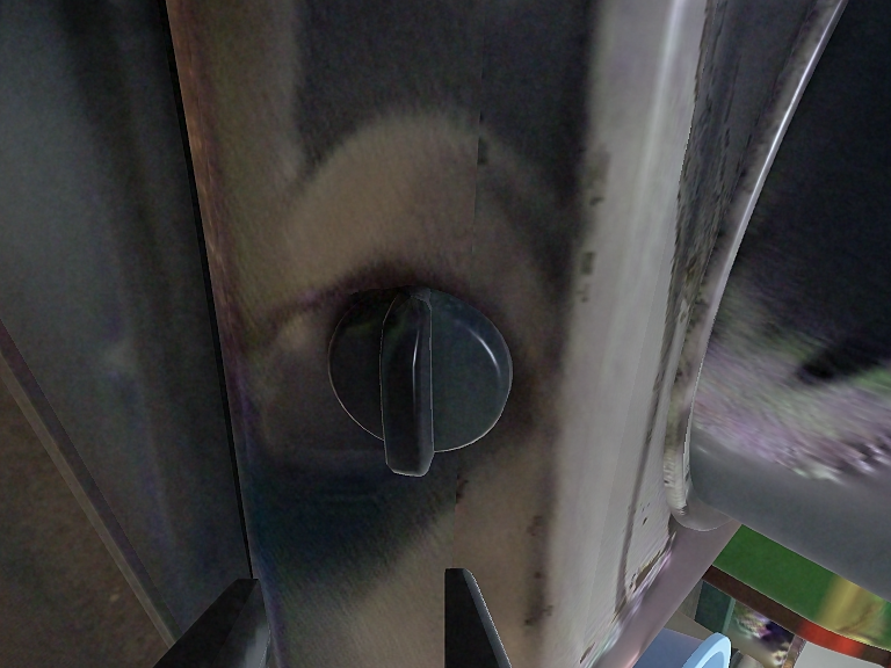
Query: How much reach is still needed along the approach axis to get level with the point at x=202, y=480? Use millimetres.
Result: 96 mm
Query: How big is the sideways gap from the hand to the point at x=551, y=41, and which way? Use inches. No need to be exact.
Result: right 1 in
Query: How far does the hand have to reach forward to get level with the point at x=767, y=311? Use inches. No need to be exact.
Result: 3 in
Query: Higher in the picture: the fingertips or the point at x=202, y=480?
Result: the point at x=202, y=480
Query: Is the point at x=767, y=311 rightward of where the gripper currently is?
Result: yes
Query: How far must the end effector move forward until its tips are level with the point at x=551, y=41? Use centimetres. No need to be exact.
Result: 6 cm
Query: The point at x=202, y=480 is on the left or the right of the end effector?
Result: left
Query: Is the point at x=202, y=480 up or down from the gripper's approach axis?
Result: down
